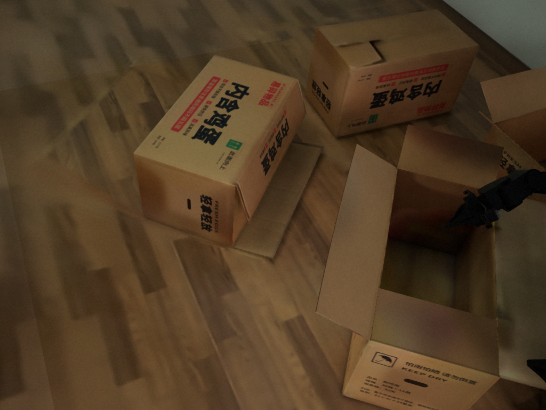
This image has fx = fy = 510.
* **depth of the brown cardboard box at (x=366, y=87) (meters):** 2.0
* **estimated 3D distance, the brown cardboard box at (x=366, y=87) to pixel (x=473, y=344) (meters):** 1.1
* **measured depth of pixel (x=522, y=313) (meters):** 1.3
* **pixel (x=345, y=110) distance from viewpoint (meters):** 2.1
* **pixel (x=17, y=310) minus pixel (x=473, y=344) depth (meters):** 0.3
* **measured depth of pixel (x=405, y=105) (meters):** 2.2
